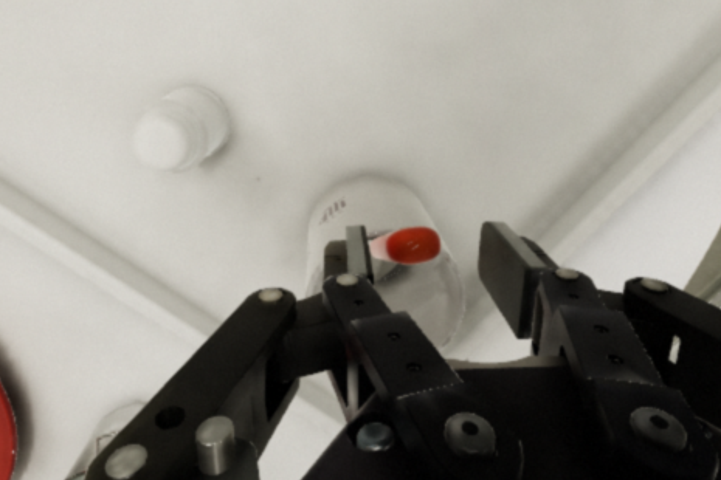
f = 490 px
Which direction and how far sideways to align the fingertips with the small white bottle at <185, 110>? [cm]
10.4 cm to the left
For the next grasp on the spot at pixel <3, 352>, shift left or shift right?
Left
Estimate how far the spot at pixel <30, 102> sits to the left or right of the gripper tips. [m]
0.210 m to the left
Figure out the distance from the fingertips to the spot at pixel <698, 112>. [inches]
9.4 in
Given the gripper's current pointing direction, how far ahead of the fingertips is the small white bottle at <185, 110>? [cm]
10.4 cm
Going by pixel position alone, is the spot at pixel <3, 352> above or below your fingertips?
Below
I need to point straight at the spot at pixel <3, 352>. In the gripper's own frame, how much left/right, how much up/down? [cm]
26.4 cm to the left, then 14.8 cm down
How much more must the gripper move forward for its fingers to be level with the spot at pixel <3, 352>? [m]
0.155 m
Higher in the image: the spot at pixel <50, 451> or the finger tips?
The finger tips
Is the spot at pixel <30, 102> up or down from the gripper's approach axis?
Up
